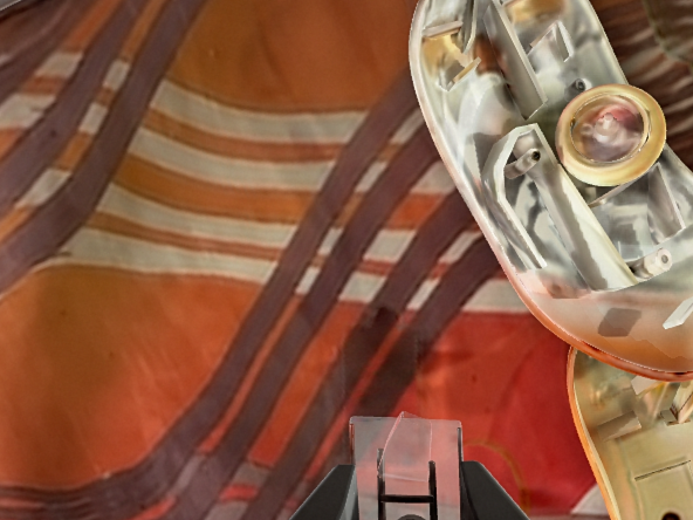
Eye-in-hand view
- Any idea how far the white mouse shell at (687, 253) is from the cream scroll wheel at (616, 142)?
- 32 mm
- Is the cream scroll wheel at (616, 142) nearer than 200 mm to the camera or not? (Y/N)
- Y
- Can you tell how far the spot at pixel (475, 109) is from the camera?
- 169 mm
- Would you say the spot at pixel (357, 512) or the spot at pixel (631, 444) is farther from the camera?
- the spot at pixel (631, 444)
- The spot at pixel (530, 159) — depth?
- 155 mm
- what depth is the white mouse shell at (687, 253) at
- 164 mm
